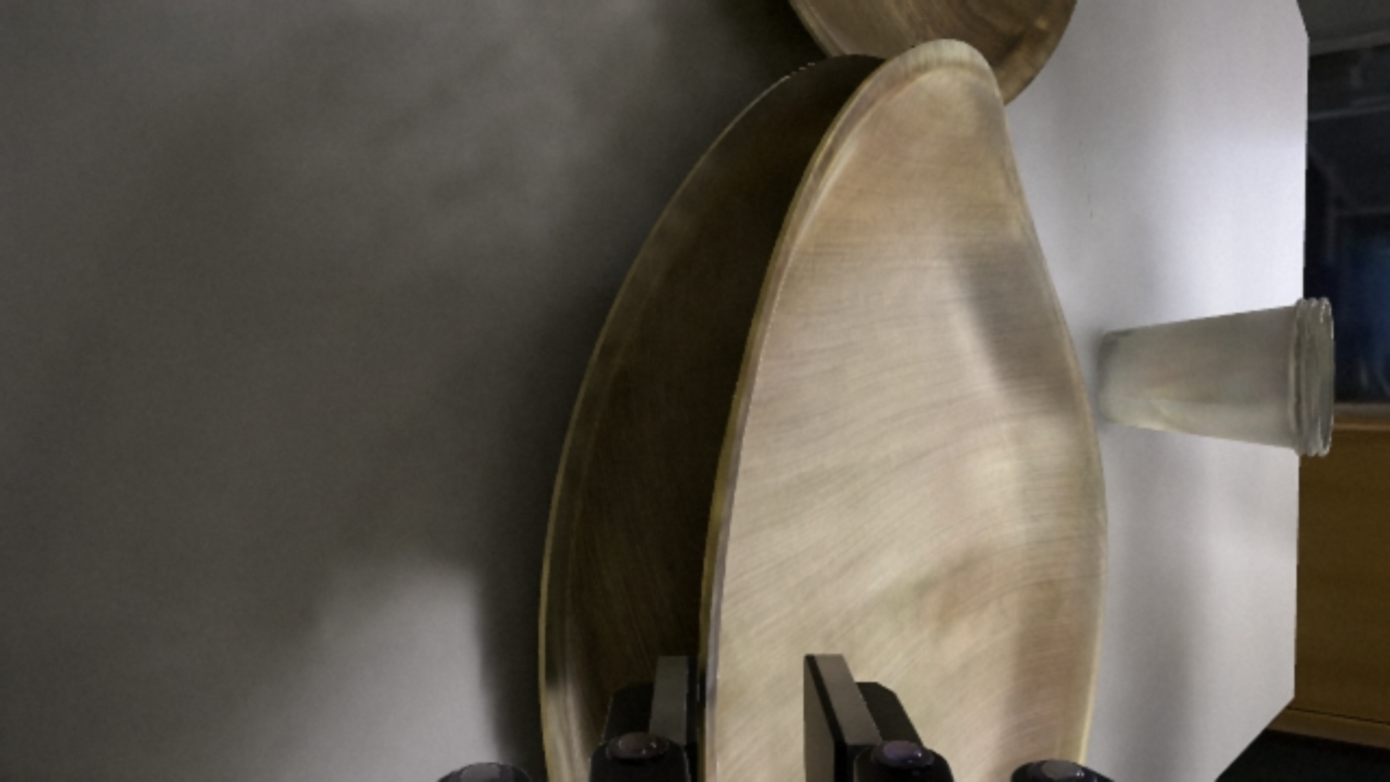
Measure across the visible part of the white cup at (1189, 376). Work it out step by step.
Physical size ~ 11.3 cm
Edges: (1097, 376), (1332, 376)
Apparent size = 1332 - 1097 = 235 px
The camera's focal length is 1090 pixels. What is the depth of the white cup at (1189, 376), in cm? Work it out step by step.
Distance = focal length * physical size / apparent size = 1090 * 11.3 / 235 = 52.4 cm
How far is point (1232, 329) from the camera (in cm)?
50.2
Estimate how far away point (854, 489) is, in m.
0.27
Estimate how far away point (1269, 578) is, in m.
1.03
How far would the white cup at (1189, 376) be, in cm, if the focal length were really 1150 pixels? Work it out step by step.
Distance = focal length * physical size / apparent size = 1150 * 11.3 / 235 = 55.3 cm
